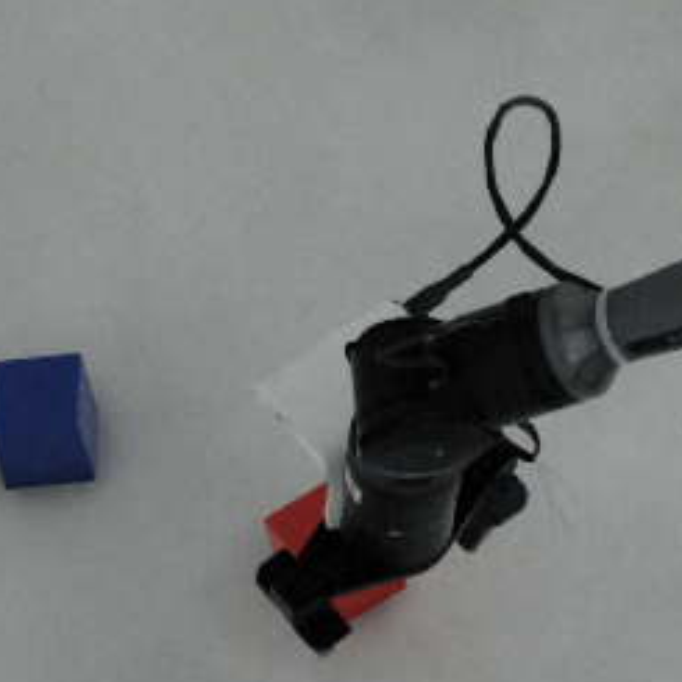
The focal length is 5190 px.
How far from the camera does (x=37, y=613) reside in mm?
2772

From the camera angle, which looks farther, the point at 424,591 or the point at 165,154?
the point at 165,154

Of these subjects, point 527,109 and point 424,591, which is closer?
point 424,591

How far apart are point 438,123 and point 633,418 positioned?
0.252 metres

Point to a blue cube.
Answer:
(59,432)

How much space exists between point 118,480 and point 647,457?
28.9 centimetres

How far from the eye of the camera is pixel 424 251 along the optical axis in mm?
2892

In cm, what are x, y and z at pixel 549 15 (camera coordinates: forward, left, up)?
(299.2, -12.0, 18.8)

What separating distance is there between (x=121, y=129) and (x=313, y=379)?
0.441 m

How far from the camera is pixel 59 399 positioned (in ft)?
9.184

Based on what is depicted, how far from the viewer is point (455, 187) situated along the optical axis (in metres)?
2.919

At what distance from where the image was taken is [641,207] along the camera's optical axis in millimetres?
2887

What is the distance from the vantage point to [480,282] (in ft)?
9.419

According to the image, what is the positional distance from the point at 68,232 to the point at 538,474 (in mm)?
337

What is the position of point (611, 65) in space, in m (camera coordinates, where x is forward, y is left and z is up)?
(2.960, -0.154, 0.157)

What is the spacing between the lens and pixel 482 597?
2731 mm

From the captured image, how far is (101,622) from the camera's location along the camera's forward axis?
2.761 metres
